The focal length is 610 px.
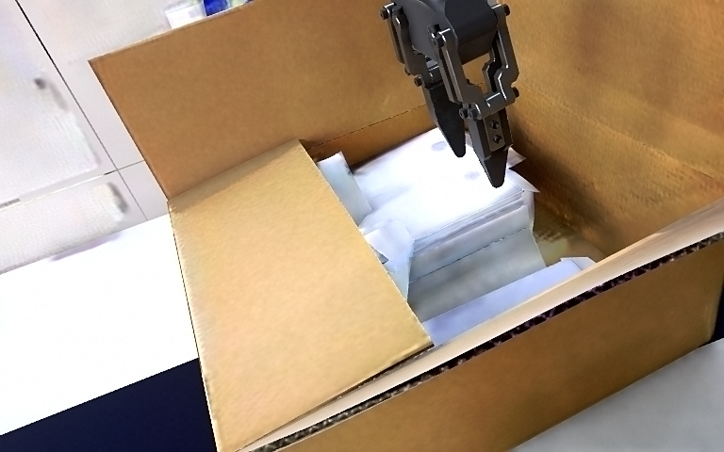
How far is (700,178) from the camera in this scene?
0.440 metres

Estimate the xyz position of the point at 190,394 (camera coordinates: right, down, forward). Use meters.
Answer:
(-0.169, 0.167, 0.599)

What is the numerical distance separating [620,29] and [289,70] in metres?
0.300

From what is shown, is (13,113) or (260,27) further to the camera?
(13,113)

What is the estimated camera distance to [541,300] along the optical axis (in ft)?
1.148

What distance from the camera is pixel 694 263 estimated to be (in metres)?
0.434

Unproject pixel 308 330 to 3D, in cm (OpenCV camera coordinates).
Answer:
(-3.6, 7.0, 40.7)

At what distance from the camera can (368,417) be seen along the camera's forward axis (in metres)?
0.384

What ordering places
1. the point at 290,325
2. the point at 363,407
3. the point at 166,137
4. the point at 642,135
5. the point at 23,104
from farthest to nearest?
the point at 23,104, the point at 166,137, the point at 642,135, the point at 290,325, the point at 363,407

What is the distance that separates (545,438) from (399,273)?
173 millimetres

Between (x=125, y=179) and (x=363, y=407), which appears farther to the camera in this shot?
(x=125, y=179)

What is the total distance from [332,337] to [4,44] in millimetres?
569

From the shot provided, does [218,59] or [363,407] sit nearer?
[363,407]

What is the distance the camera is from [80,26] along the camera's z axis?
27.85 inches

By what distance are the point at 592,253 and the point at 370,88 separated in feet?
0.921

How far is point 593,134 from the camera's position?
544 millimetres

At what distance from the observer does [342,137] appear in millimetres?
626

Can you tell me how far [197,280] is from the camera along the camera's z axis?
0.485 m

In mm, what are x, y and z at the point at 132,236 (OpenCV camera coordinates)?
(-322, 15, 849)

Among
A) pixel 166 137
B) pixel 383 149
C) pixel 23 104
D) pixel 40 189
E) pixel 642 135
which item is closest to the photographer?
pixel 642 135

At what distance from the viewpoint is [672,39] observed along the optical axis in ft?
1.372

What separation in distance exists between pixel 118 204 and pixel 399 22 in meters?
0.607

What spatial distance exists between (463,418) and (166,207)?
587 mm
